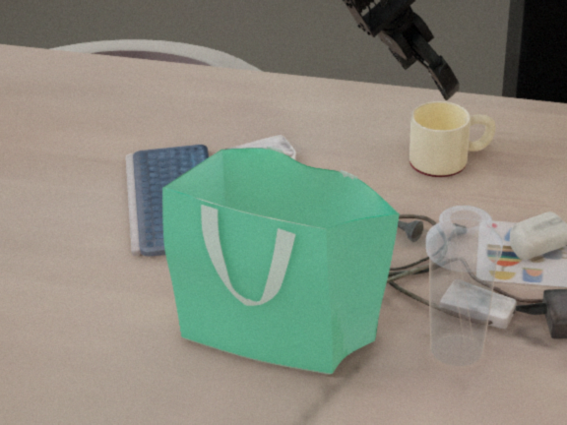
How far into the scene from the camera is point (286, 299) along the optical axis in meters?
1.930

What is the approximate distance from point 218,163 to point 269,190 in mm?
82

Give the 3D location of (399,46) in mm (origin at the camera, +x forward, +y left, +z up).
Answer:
(2227, -170, 244)

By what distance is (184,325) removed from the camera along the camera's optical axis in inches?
80.70

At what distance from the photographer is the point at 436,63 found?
7.317ft

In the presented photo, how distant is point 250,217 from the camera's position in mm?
1874

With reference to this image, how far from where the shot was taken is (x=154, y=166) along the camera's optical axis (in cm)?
240.7

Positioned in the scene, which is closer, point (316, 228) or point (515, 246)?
point (316, 228)

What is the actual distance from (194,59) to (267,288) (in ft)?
3.291

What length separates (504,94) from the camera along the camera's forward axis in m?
2.970

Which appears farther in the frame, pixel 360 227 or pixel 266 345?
pixel 266 345

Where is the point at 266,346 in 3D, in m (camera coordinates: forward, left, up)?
(2.003, 0.023, -0.178)

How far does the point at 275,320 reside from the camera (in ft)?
6.449

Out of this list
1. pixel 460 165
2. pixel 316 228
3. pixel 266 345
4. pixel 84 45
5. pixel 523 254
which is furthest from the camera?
pixel 84 45

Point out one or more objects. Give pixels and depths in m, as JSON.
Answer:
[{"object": "green tote bag", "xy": [321, 270], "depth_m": 1.879}, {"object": "cream mug", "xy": [447, 143], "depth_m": 2.354}]

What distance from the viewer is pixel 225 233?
1902mm

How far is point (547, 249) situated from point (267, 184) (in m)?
0.468

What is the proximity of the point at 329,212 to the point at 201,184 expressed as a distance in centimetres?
17.6
